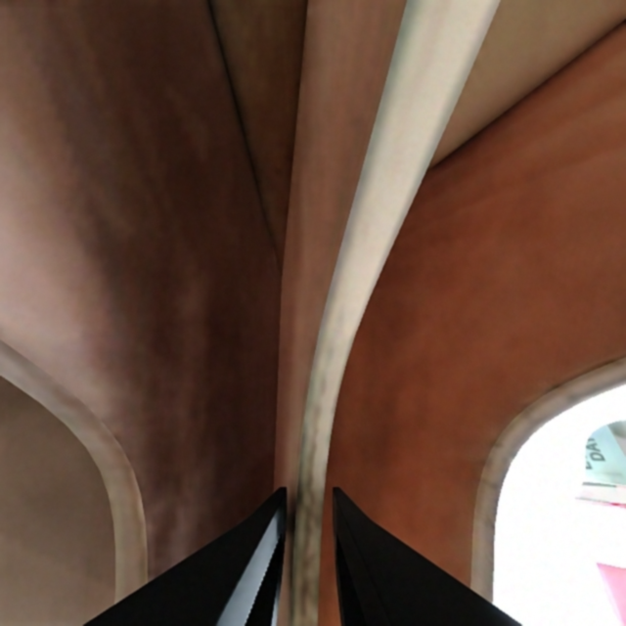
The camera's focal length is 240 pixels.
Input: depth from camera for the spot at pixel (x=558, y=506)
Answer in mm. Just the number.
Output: 273
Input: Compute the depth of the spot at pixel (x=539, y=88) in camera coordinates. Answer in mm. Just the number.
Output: 177
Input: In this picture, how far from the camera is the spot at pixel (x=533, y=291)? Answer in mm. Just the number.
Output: 144
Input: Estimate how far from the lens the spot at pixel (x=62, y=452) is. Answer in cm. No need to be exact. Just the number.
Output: 17
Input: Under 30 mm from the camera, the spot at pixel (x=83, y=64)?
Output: no
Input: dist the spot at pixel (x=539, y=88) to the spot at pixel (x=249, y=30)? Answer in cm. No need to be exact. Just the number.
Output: 21
